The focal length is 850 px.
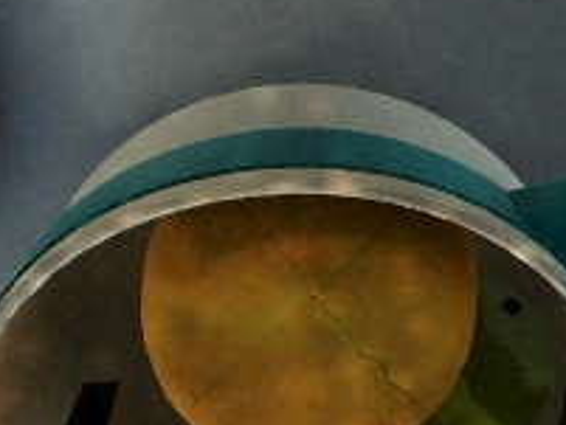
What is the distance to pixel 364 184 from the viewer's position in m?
0.121

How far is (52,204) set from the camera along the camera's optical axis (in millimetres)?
221

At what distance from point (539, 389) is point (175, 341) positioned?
0.079 meters

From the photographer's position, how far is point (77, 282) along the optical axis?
0.640ft

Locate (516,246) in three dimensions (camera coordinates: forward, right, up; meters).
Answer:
(0.124, 0.035, -0.005)

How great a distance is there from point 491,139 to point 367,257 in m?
0.092

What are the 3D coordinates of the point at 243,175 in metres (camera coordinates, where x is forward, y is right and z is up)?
(0.123, -0.006, 0.005)

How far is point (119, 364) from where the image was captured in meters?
0.207

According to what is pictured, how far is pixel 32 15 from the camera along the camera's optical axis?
20.0cm

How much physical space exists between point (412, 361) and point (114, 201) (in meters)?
0.052

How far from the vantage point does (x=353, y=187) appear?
0.120 metres

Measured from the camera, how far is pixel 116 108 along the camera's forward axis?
20.9 cm

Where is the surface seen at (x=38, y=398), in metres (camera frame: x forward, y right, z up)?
(0.184, -0.053, -0.041)

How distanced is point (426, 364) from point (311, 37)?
0.094 m

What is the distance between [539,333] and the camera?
0.578 feet

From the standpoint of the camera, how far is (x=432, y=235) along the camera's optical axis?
5.30 inches

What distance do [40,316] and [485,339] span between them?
0.095 meters

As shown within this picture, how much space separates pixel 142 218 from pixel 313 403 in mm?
39
